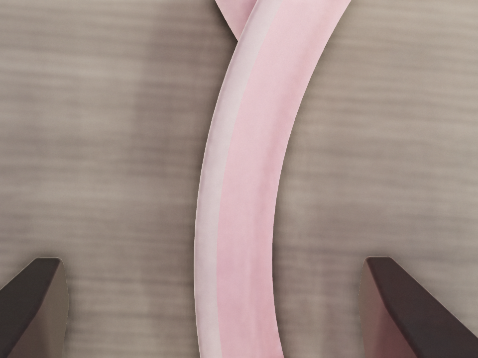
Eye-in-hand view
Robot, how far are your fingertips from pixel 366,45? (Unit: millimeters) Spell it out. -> Fifty-six millimetres.
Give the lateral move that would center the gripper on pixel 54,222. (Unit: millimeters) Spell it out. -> Left: thirty millimetres.
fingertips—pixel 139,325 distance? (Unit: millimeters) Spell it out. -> Twenty-six millimetres.
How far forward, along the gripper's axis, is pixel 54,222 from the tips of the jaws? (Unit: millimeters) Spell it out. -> Nineteen millimetres.
